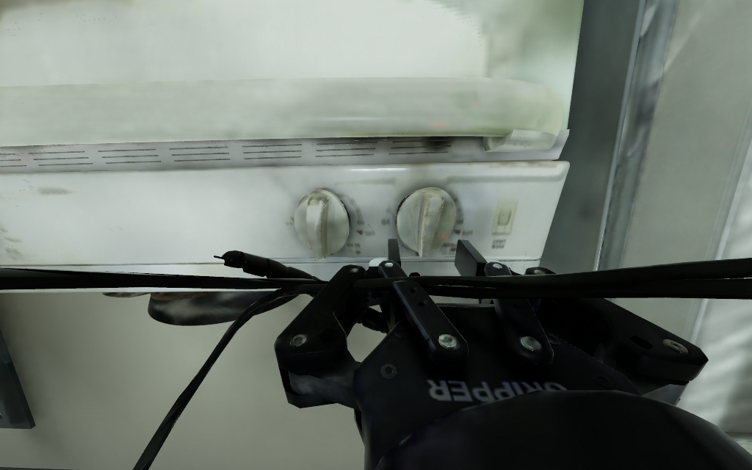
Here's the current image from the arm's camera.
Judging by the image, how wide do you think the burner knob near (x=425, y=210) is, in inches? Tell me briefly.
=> Best guess: 2.2 inches.
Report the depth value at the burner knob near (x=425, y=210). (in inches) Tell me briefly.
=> It's roughly 6.7 inches from the lens.
